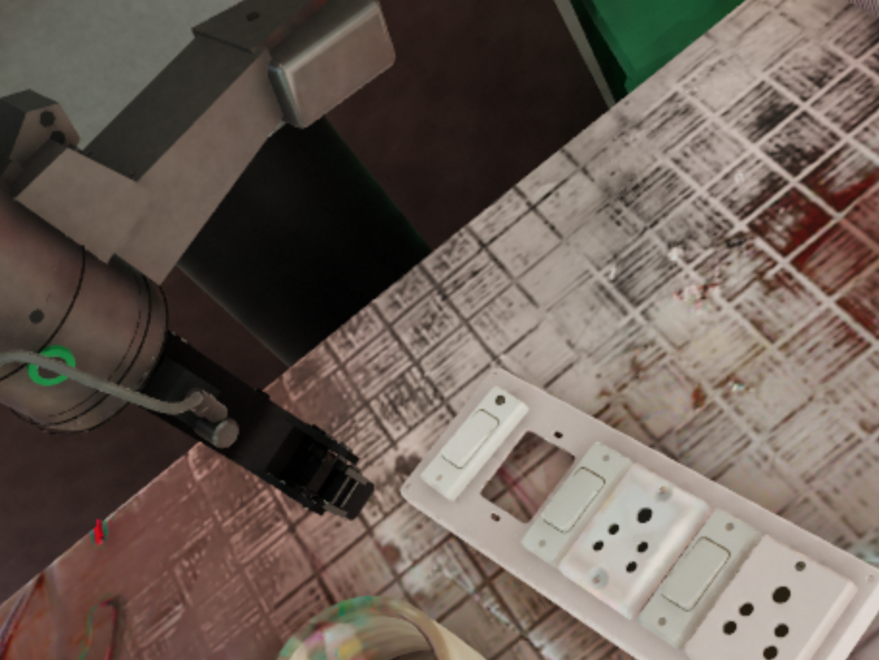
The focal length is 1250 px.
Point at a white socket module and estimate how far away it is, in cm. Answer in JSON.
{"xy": [631, 560], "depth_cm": 51.5}
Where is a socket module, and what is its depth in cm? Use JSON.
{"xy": [806, 606], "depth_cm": 46.9}
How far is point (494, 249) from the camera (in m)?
0.667
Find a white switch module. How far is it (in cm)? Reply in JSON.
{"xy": [561, 510], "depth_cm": 54.1}
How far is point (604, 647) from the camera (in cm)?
53.1
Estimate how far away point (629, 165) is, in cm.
65.7
